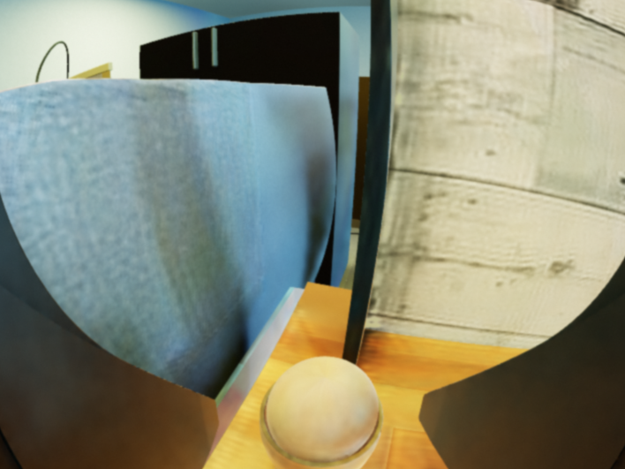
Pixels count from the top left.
To line the gripper up with the point at (447, 160), it needs to move 2.9 in to the right.
Relative to where the gripper currently aims, the point at (596, 255) lies 7.5 in to the right and 1.6 in up.
I need to move sideways to line up with the point at (325, 345), and the move is 0.5 in to the right.
